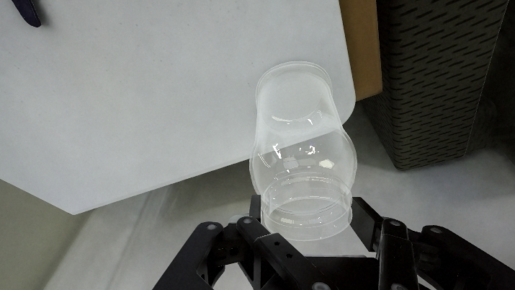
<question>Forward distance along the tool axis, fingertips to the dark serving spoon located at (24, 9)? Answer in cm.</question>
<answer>8.1 centimetres</answer>
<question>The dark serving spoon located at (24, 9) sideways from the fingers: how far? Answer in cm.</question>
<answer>left: 24.8 centimetres</answer>
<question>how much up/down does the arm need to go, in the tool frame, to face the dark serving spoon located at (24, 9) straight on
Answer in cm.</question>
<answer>up: 15.4 centimetres</answer>
